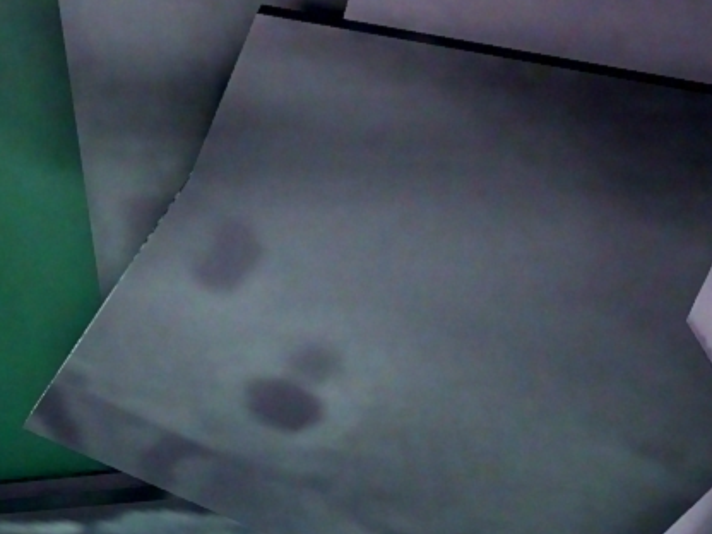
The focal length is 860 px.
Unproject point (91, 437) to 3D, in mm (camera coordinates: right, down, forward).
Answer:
(-35, 23, 116)

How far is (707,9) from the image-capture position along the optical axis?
7.9 centimetres

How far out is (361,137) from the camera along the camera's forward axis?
8.7 cm

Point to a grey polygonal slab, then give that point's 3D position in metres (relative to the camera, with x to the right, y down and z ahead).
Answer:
(526, 408), at (0.020, 0.017, 0.106)

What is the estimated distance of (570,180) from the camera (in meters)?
0.087

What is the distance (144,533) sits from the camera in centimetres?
13.7

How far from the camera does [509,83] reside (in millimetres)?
82

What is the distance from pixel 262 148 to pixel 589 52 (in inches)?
1.32

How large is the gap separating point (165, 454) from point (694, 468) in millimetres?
67

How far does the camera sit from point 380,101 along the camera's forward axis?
8.4 cm

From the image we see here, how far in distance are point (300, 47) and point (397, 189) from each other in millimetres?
18

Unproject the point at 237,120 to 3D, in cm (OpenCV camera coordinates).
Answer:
(-1.2, -1.5, 8.7)

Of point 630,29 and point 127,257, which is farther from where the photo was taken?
point 127,257

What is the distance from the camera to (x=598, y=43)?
0.269 feet

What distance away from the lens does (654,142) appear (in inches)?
3.32

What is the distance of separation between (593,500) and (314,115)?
6.3 cm

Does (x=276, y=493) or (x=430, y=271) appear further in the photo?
(x=276, y=493)

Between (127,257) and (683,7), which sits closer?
(683,7)
